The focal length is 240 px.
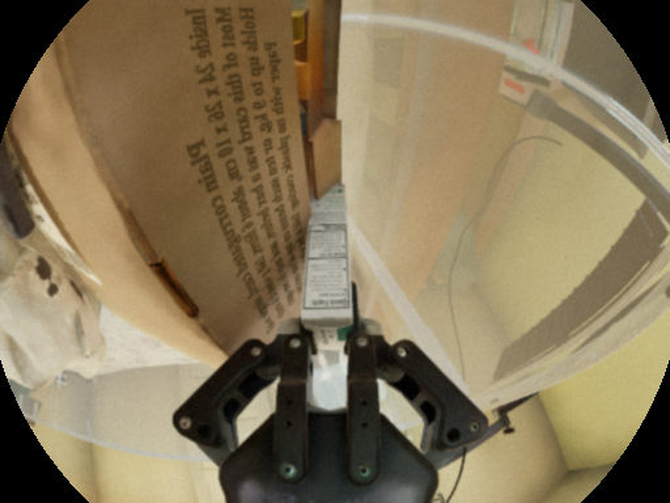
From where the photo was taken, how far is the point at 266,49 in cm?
6.5

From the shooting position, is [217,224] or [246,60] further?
[217,224]

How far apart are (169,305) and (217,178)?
60 millimetres

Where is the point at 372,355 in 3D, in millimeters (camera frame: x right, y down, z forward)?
(16, 45, 98)

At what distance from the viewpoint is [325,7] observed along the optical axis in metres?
0.080

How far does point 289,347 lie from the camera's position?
10.0cm

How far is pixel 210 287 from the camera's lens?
91 mm

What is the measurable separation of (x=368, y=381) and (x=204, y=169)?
98 millimetres

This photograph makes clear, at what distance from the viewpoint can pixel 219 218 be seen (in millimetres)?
84

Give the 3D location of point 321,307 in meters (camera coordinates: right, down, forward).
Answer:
(-0.006, 0.025, 0.108)

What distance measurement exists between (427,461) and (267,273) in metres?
0.115

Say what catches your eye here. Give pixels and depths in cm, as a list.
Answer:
- small white carton (325, 241): 13.3 cm

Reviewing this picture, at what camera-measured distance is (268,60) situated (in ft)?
0.228

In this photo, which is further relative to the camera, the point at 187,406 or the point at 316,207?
the point at 316,207

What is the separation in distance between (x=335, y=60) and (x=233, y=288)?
0.433 ft

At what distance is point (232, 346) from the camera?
11.5 cm

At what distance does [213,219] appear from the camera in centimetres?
8.2

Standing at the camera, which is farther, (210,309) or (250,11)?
(210,309)
